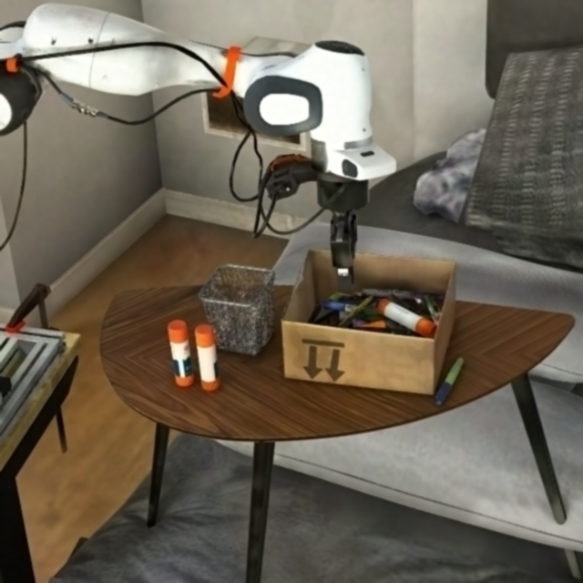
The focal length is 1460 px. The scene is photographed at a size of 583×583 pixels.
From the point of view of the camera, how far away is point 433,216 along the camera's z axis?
3580mm

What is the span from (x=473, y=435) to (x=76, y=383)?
5.169 ft

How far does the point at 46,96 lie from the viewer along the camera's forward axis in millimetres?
3909

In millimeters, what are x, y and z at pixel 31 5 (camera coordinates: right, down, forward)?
(-670, -736, 3768)

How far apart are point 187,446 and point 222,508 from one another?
0.743 feet

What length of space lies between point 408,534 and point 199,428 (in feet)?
2.050

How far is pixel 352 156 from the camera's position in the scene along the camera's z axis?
2.034 meters

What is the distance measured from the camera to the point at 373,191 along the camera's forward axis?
12.275ft

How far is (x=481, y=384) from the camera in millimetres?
2162

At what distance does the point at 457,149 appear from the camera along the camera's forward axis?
3646 mm

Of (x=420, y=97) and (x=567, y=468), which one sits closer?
(x=567, y=468)

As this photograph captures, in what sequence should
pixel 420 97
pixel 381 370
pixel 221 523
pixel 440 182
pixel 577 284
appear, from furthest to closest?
pixel 420 97 > pixel 440 182 > pixel 577 284 > pixel 221 523 > pixel 381 370

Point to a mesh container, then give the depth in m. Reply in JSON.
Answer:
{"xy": [255, 342], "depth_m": 2.289}

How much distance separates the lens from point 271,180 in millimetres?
2063

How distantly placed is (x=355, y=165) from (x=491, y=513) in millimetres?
770

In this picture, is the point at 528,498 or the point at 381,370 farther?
the point at 528,498

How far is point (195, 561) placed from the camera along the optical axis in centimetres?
253.6

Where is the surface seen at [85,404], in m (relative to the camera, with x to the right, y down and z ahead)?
(-0.534, 0.293, 3.781)

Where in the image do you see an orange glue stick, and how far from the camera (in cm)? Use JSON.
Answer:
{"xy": [182, 365], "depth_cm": 219.1}
